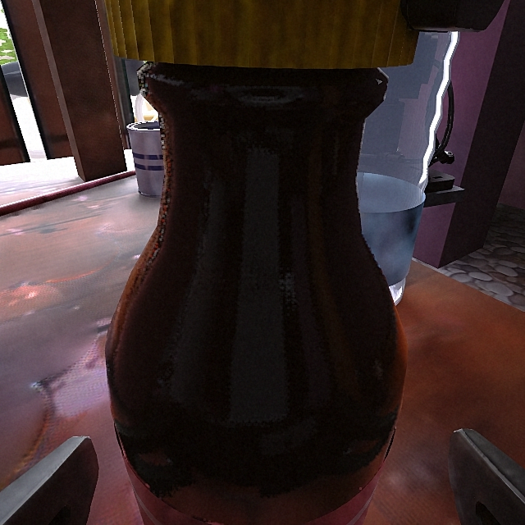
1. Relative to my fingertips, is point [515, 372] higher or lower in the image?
higher
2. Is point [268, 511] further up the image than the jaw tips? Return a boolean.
false
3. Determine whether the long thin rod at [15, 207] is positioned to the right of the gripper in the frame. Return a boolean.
false
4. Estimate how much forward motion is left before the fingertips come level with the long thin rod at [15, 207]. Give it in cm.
24.5 cm
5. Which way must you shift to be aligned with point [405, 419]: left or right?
right
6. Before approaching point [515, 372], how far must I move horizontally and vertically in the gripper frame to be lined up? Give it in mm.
109 mm to the right; 29 mm down
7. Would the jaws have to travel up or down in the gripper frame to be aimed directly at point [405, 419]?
down
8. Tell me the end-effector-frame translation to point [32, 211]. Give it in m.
0.211 m to the left; 0.017 m down; 0.250 m forward
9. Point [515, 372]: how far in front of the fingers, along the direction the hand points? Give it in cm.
6.1 cm
